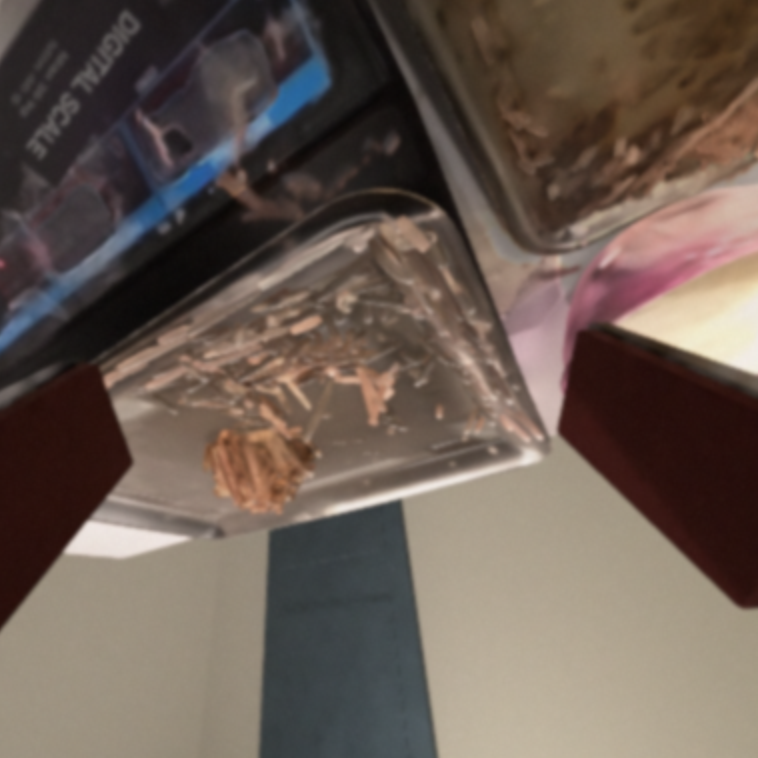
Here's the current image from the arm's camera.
- depth at the shredded filling ball seen at [267, 473]: 21 centimeters
- shift to point the gripper at point [207, 55]: left: 4 centimeters, up: 8 centimeters
- left or right from the gripper to the shredded filling ball seen at [267, 473]: left
- fingertips to point [207, 55] along approach axis: 8 centimeters
